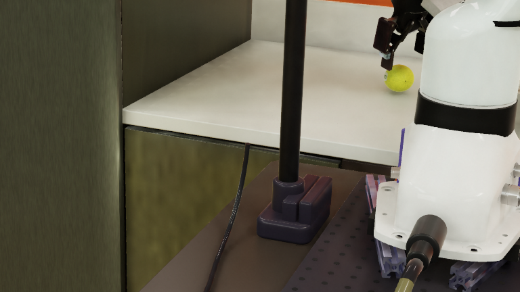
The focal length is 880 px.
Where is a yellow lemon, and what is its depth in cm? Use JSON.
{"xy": [399, 78], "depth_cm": 160.2}
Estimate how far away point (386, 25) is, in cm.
149.3
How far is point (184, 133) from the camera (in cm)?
146.3
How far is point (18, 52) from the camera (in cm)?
148.8
